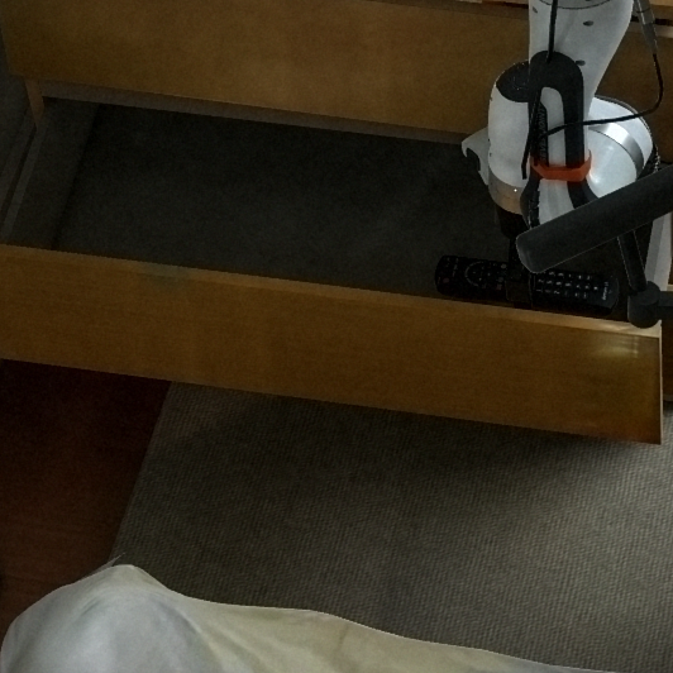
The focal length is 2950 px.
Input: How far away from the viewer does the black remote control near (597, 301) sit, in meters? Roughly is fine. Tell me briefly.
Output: 3.4 m.
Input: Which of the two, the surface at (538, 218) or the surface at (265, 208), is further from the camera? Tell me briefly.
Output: The surface at (265, 208), I'd say.
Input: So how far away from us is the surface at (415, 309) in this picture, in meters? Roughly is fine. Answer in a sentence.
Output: I'd say 3.3 m.
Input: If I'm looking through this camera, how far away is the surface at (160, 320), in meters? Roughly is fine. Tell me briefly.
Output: 3.4 m, roughly.
